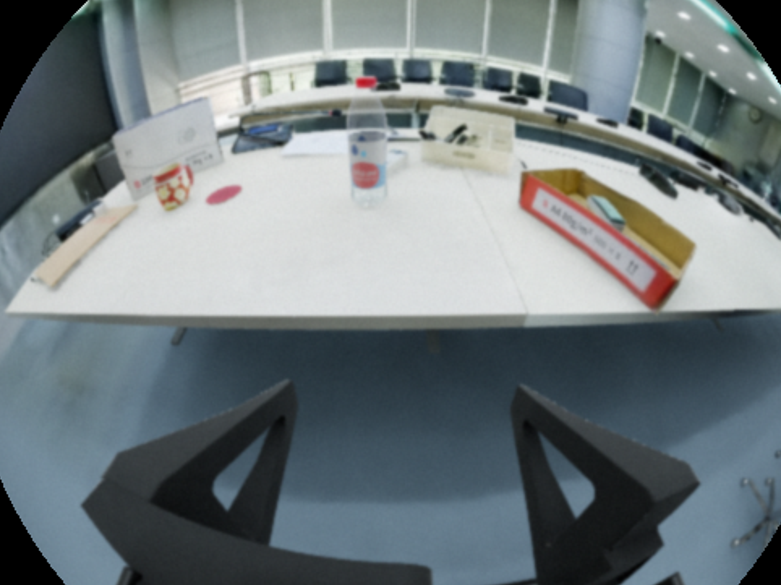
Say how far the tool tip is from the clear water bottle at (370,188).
44.2 centimetres.
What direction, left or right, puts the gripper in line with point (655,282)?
Right.
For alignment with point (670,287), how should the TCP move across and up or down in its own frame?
Right: 39.0 centimetres / down: 3.0 centimetres.
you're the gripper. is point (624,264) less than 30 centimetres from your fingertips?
No.
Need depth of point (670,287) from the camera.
32.0 centimetres.
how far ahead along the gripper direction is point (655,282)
23.9 centimetres.
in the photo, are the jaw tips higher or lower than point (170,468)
Higher.
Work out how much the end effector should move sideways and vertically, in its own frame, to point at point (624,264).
Right: 34.4 centimetres / down: 2.3 centimetres.
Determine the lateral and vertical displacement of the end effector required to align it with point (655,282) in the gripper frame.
Right: 37.6 centimetres / down: 3.2 centimetres.
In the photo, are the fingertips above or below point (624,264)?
Below.
